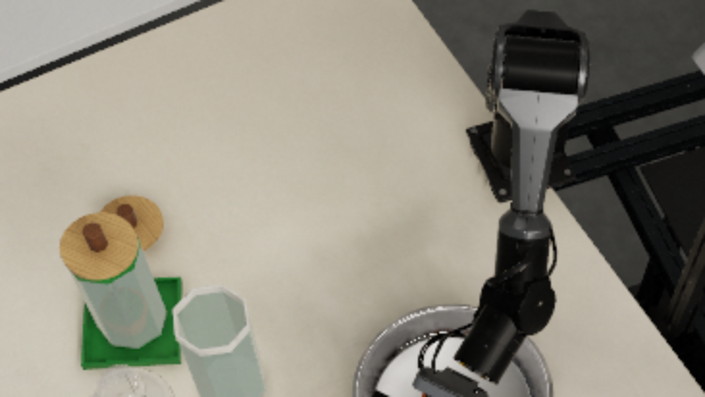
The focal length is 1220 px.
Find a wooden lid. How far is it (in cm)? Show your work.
Pixel: (95, 253)
Endpoints: (60, 245), (138, 245)
Size in the image = 138 - 60 = 78 px
Real size ~ 8.3 cm
Depth = focal length * real size / size in the image = 1220 * 8.3 / 78 = 129.8 cm
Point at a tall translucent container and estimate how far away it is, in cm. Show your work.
Pixel: (118, 301)
Endpoints: (92, 317), (156, 285)
Size in the image = sqrt((156 - 92)**2 + (317 - 285)**2) = 72 px
Real size ~ 8.1 cm
Depth = focal length * real size / size in the image = 1220 * 8.1 / 72 = 137.2 cm
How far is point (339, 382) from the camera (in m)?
1.497
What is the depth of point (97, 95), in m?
1.644
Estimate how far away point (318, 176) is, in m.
1.620
